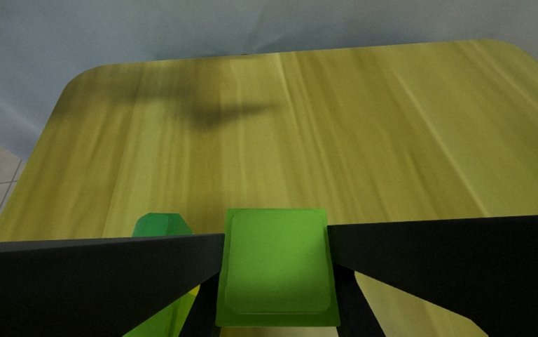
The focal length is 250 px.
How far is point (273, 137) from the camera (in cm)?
25.5
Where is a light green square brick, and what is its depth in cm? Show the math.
Pixel: (290, 244)
Endpoints: (221, 267), (332, 267)
Size in the image = 332 − 221 = 111 px
True size ≈ 3.1 cm
Distance = focal length × true size / size in the image = 250 × 3.1 / 111 = 7.0 cm
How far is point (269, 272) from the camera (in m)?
0.06
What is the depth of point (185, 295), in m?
0.14
